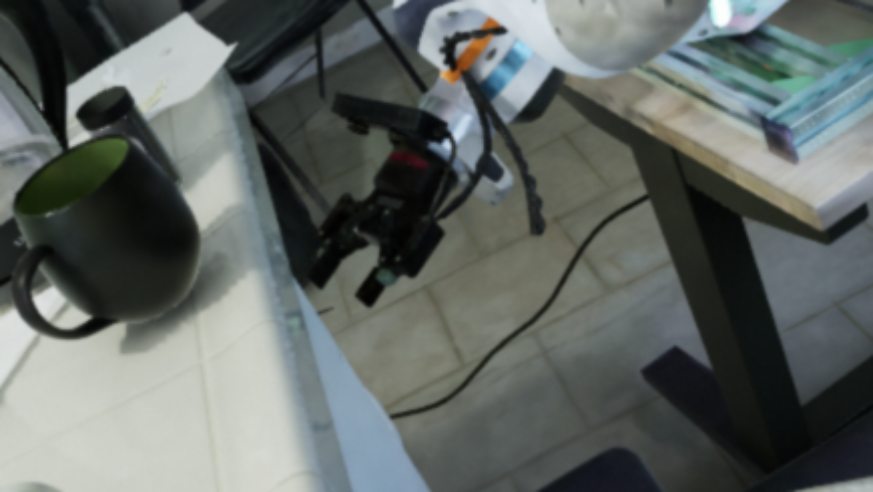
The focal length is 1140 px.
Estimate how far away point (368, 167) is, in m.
2.859
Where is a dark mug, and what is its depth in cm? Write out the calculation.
Location: (137, 231)
Edges: (73, 146), (121, 322)
Apparent span = √((121 - 73)² + (322 - 146)²) = 182 px
Real span ≈ 12.8 cm
Distance from the camera = focal length × real span / apparent span = 1140 × 12.8 / 182 = 80.2 cm
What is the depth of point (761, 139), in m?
1.037
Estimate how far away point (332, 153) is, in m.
2.988
